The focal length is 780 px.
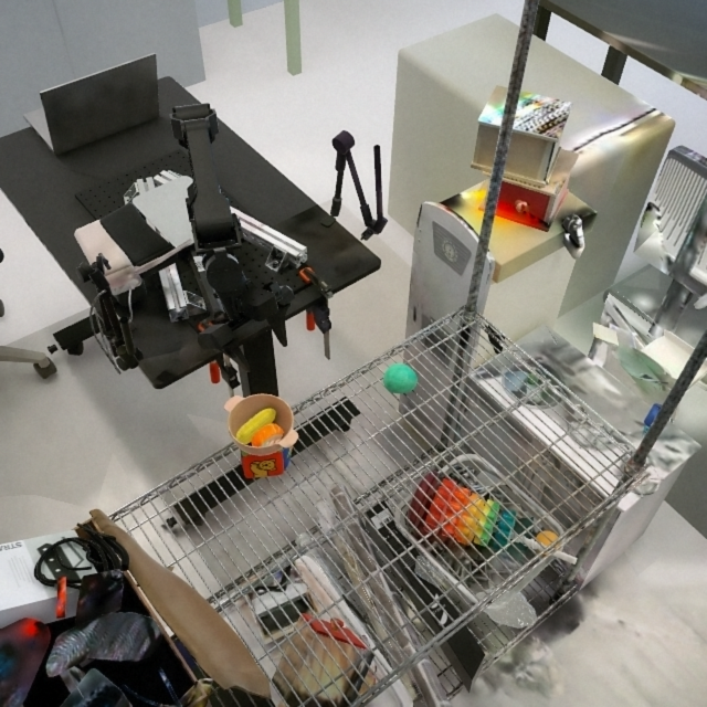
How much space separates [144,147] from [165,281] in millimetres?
576

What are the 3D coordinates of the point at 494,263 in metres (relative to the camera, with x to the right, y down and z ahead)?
(0.311, -0.199, 1.714)

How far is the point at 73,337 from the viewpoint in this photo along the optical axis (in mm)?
2538

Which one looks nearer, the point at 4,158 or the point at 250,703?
the point at 250,703

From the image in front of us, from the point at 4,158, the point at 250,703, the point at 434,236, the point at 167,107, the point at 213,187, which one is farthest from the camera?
the point at 167,107

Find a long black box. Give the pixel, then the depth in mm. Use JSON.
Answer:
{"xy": [467, 650], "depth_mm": 1744}

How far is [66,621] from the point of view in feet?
3.794

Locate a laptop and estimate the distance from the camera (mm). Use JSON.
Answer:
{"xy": [114, 98], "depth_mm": 2015}

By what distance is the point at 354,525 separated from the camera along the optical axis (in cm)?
201.0

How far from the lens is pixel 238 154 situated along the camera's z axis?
2.071 m

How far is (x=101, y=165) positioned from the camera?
2.032m

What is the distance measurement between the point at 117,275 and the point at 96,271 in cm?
11.9

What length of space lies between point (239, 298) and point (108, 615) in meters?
0.534

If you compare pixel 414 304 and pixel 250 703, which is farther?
pixel 414 304

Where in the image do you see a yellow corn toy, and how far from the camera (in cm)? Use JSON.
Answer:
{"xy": [246, 430], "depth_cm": 142.1}

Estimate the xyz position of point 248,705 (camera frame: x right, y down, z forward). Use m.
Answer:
(-0.209, 0.699, 1.543)

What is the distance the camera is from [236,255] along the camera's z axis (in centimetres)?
180.6

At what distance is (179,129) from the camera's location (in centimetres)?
137.7

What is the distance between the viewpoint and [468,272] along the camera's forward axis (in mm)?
1790

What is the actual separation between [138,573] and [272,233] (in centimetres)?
89.3
